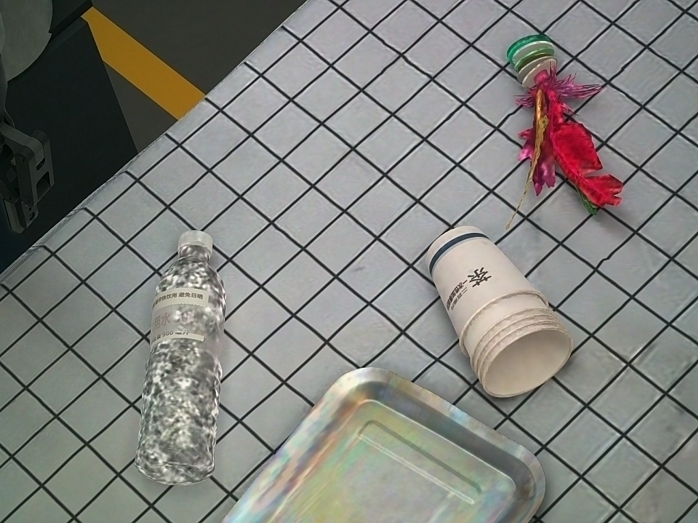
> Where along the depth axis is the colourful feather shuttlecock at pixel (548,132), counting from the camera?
Approx. 1.77 meters.
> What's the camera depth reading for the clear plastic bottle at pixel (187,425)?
Approx. 1.62 meters.
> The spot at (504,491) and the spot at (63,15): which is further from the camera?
The spot at (63,15).
